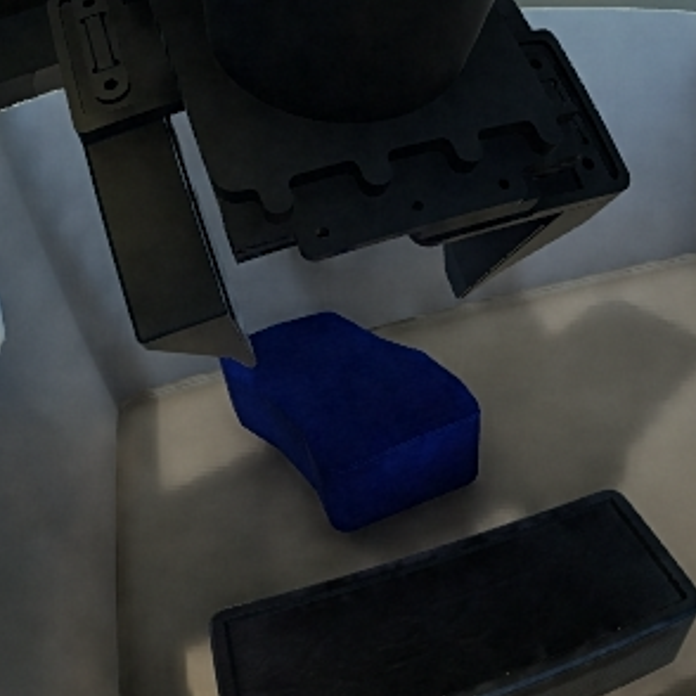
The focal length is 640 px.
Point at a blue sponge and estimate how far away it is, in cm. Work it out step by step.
Location: (344, 389)
Endpoints: (294, 466), (422, 350)
Apparent size = sqrt((422 - 294)**2 + (466 - 350)**2) = 173 px
Real size ~ 6.7 cm
Depth = focal length * real size / apparent size = 640 * 6.7 / 173 = 24.8 cm
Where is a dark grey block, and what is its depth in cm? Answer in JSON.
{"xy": [491, 664], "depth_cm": 14.1}
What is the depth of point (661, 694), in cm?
14.8
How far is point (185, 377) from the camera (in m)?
0.312
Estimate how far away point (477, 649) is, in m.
0.145
